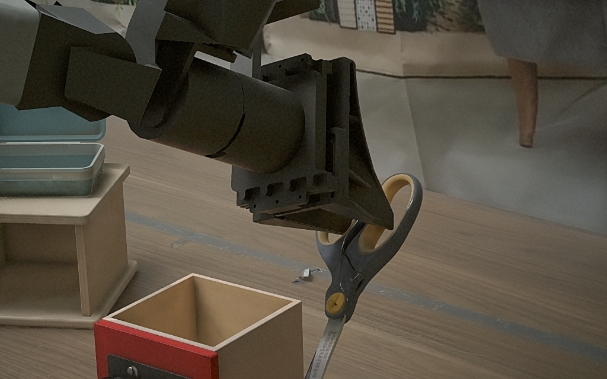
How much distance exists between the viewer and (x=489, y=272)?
149.1 centimetres

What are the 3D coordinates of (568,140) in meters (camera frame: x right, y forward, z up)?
(0.281, 1.599, 0.052)

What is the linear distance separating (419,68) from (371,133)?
12.6cm

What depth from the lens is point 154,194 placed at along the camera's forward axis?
1736 millimetres

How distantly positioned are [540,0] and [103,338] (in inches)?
24.59

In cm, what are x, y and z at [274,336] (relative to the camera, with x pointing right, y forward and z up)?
(-2.3, 118.3, -11.5)

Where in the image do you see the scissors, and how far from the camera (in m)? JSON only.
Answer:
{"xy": [342, 254], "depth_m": 1.029}

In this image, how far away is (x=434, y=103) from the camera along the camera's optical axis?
5.509ft

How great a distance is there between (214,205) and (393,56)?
0.854 feet

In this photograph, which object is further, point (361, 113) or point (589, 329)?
point (361, 113)

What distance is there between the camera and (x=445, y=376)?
1276 mm

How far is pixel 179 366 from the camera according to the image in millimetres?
1136

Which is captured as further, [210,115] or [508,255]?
[508,255]

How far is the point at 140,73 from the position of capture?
34.16 inches

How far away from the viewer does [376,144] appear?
69.29 inches

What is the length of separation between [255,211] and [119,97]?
6.18 inches

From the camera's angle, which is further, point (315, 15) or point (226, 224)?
point (315, 15)

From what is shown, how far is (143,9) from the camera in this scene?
0.909 m
